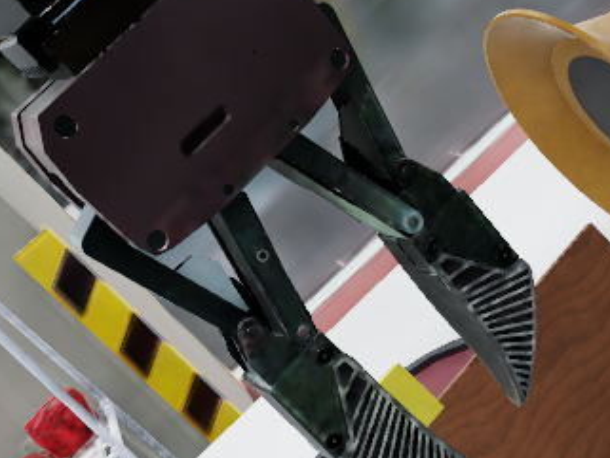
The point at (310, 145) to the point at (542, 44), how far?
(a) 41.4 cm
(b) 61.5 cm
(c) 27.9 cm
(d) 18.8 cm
c

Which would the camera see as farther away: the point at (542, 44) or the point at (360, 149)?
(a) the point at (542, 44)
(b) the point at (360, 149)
a

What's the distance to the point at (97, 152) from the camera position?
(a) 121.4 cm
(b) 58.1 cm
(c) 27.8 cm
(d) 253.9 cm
c

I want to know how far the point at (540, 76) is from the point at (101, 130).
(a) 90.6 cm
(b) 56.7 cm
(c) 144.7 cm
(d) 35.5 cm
d

